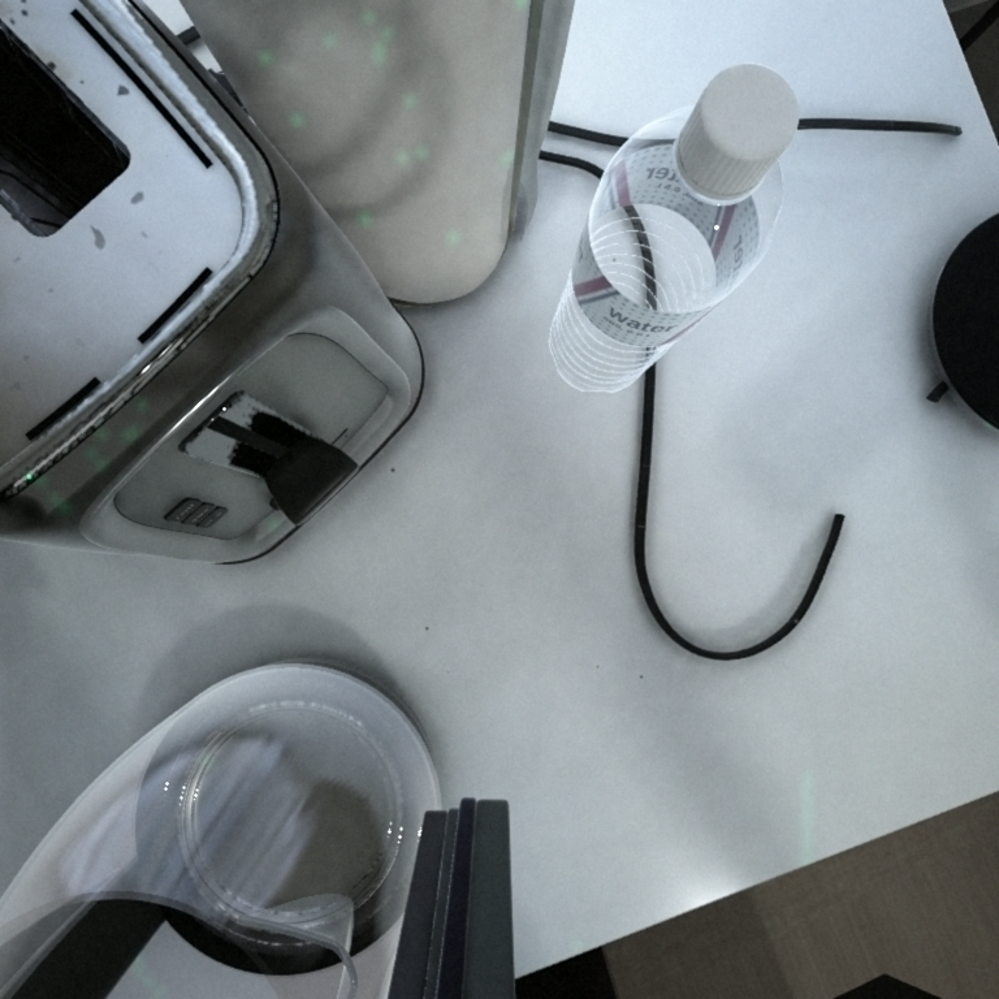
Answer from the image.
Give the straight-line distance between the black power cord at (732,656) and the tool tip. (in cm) 29.2
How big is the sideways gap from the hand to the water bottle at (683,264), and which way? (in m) right: 0.063
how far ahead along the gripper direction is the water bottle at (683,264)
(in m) 0.114
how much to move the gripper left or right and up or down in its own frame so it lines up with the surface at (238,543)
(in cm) left: 12.6, up: 1.9
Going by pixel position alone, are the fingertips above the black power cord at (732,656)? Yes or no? no
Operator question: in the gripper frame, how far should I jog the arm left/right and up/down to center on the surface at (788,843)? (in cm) right: 17.5, down: 16.3
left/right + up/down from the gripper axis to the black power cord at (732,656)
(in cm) right: 13.8, down: 5.0
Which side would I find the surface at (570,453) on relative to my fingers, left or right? right
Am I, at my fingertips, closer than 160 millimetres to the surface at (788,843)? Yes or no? no
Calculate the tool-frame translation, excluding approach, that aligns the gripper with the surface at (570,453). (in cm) right: 4.7, up: 6.7
